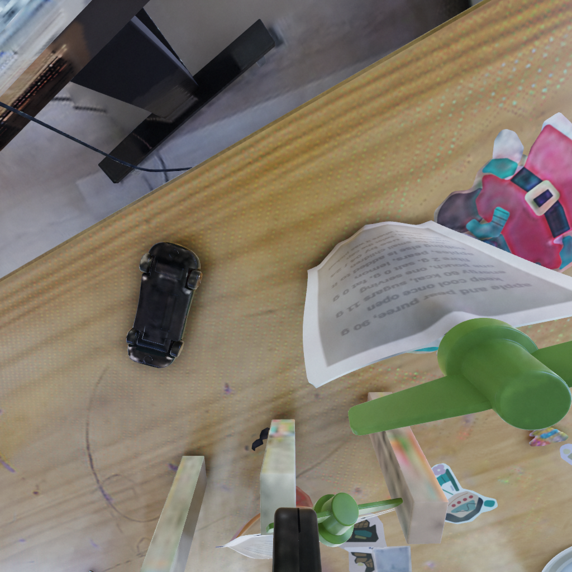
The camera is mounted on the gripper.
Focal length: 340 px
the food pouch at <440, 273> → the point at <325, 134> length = 94mm
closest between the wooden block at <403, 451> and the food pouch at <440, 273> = the food pouch
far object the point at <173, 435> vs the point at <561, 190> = the point at <173, 435>
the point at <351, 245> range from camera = 161mm
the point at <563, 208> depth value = 175mm
